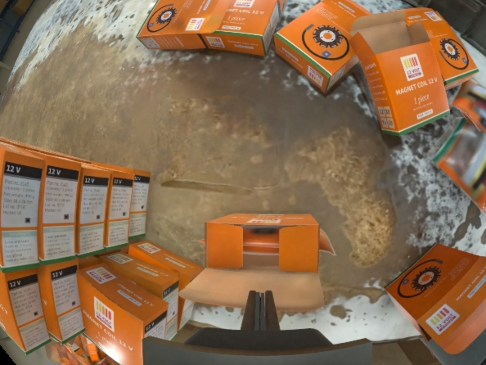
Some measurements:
Q: The stacked orange box at <51, 287> vs the open orange box at <253, 4>, closer to tool tip?
A: The stacked orange box
Q: The orange box at <437, 300>: still ahead of the fingertips after they advance 11 centimetres in the direction they face? (Y/N)
A: N
Q: I need the offset from my fingertips to the point at <423, 35> along my own left/right, up/down and forward/back axes. A rough figure will do.
A: 23 centimetres to the right, 27 centimetres up and 9 centimetres forward
Q: what's the forward distance to the point at <173, 325> from the fingertips along the gripper's pointing direction
A rough figure will do.
A: Roughly 12 centimetres
Q: Would the gripper have to move left or right to meet the orange box at <437, 300>?
A: Right
Q: TCP to the point at <47, 171>, side/vertical/depth components? A rough figure will do.
A: 19 centimetres to the left, 8 centimetres up and 2 centimetres forward
Q: What translation, sideways and vertical only, points the jaws at the point at <173, 325>? A rough figure will do.
A: 12 centimetres to the left and 13 centimetres down
